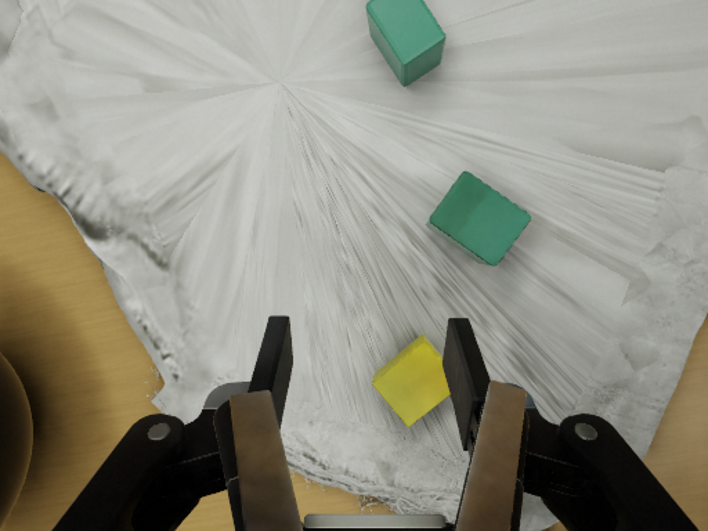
Can you estimate how wide the green block at pixel (473, 212) actually is? Tell me briefly. Around 37mm, I'd say.
What is the depth value of the green block at pixel (473, 212)? Tell me briefly. Around 215mm.
Please estimate how far the yellow block at pixel (419, 379) lies from the green block at pixel (473, 212). Tell me briefly. ~89mm
